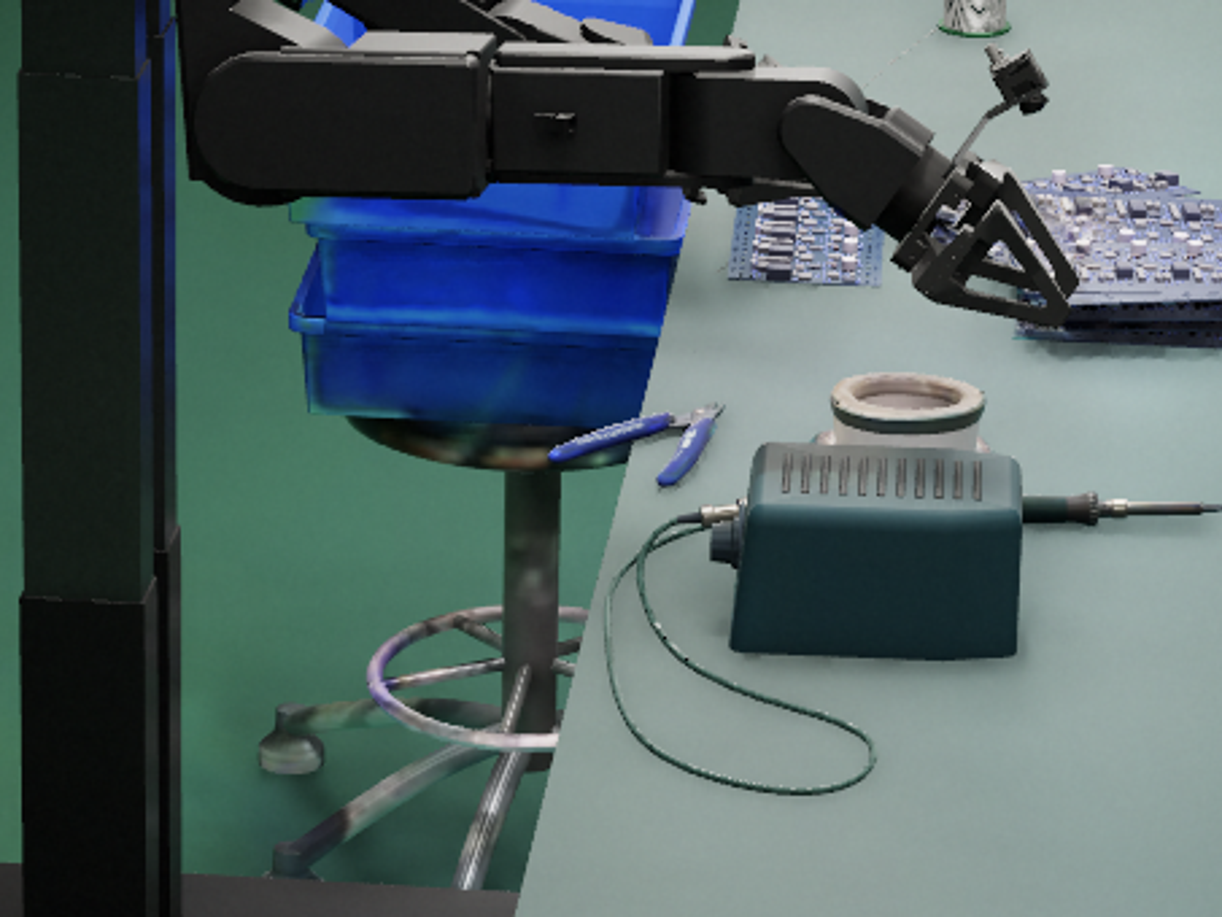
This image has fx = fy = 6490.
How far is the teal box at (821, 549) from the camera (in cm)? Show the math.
True span: about 18.2 cm
Opposite edges: (709, 545), (1021, 557)
Apparent span = sqrt((1021 - 709)^2 + (557 - 545)^2) = 312 px
Depth = focal length * true span / apparent span = 6490 * 18.2 / 312 = 378.6 cm
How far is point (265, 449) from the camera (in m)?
6.126
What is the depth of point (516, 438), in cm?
488.9
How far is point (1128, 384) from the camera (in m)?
4.196
